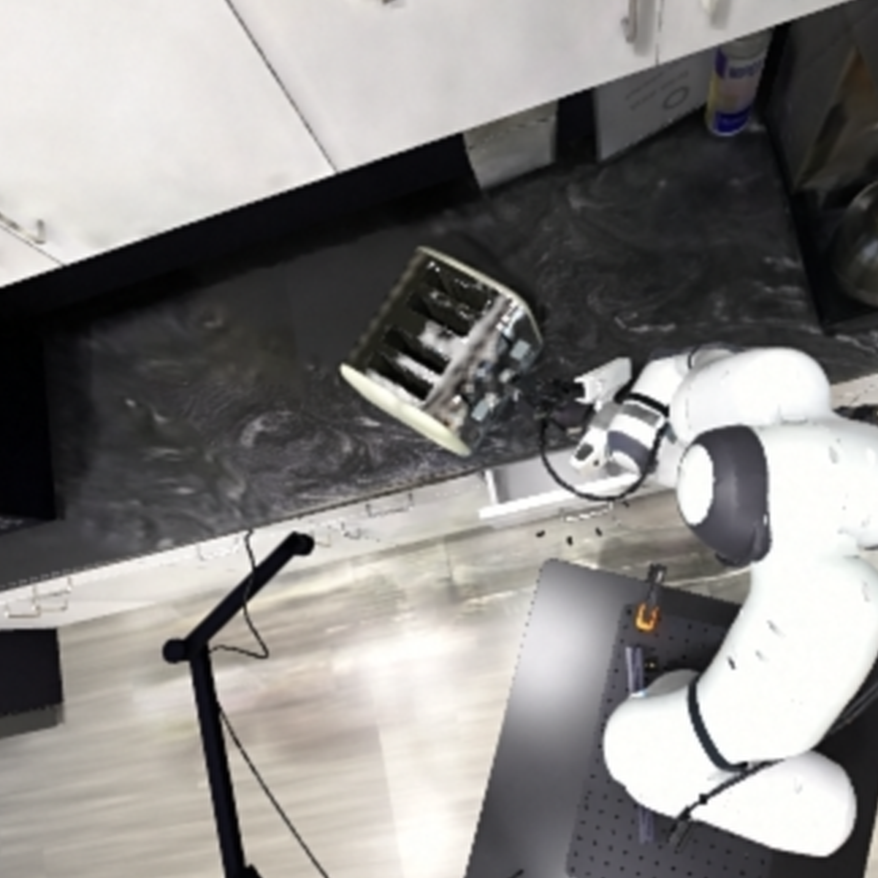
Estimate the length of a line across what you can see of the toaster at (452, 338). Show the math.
True size ≈ 27.4 cm
Opposite edges: (401, 419), (491, 279)
Size in pixels = √((491 − 401)² + (419 − 279)²) = 166 px
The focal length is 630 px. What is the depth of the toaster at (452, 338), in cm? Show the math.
Depth = focal length × true size / size in pixels = 630 × 27.4 / 166 = 104.0 cm
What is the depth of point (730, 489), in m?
0.497
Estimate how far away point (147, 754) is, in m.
2.146
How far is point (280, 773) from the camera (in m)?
2.050
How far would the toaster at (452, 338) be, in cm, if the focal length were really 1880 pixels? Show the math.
Depth = focal length × true size / size in pixels = 1880 × 27.4 / 166 = 310.3 cm
